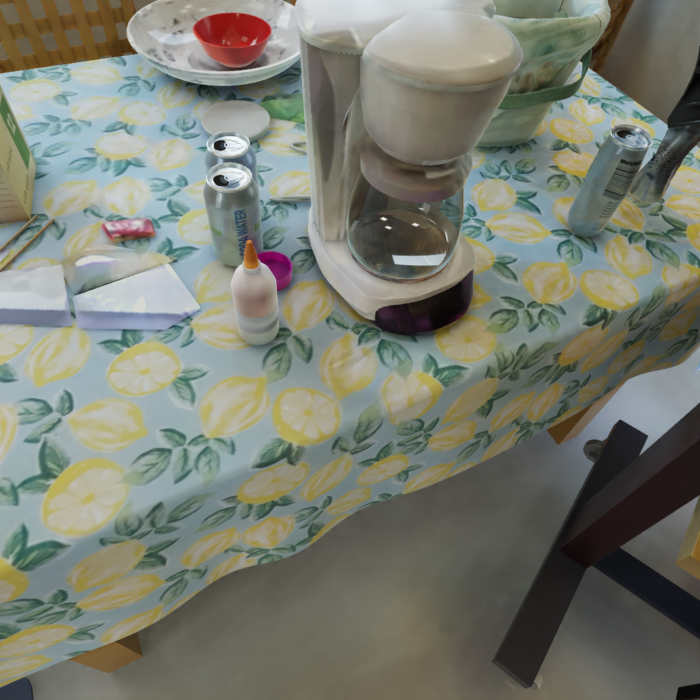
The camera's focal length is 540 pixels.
**Question:** What is the distance between the camera and the red bowl at 233,37? Answer in cm.
**Answer:** around 103.4 cm

**Question:** What is the distance between the camera and the spot at pixel 200,690? Answer in cm.
**Answer:** around 106.6 cm

**Question:** What is the distance between the camera and the clear wrapper at 84,268? Answer in cm.
**Answer:** around 69.0 cm

**Question:** What is the distance between the camera and the drink can at 616,170? Answer in cm.
**Answer:** around 70.6 cm

**Question:** What is the distance between the camera and the white flat packet at 20,289? Answer in cm.
**Answer:** around 66.7 cm

**Question:** What is the distance between the camera and the spot at pixel 385,673? Answer in cm.
**Answer:** around 110.4 cm

**Question:** Give me the direct distance from the clear wrapper at 84,268 to the red bowl at 233,37. Answer in cm.
**Answer:** around 61.4 cm

